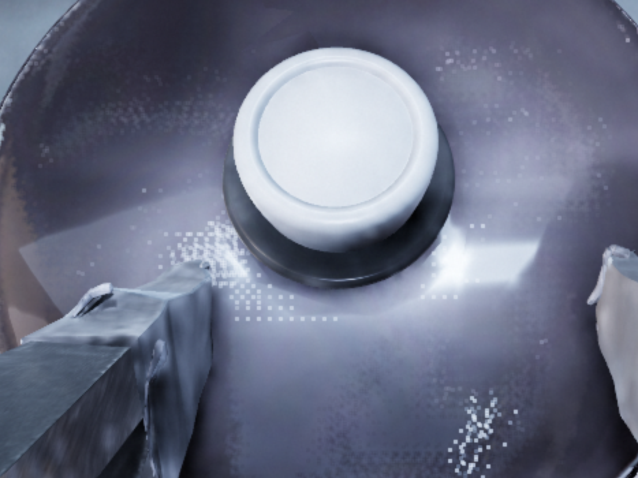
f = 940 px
The depth at the surface at <137, 183> is 14 cm.
To aim the arm at the surface at <137, 183>, jog it 4 cm left and 0 cm up.
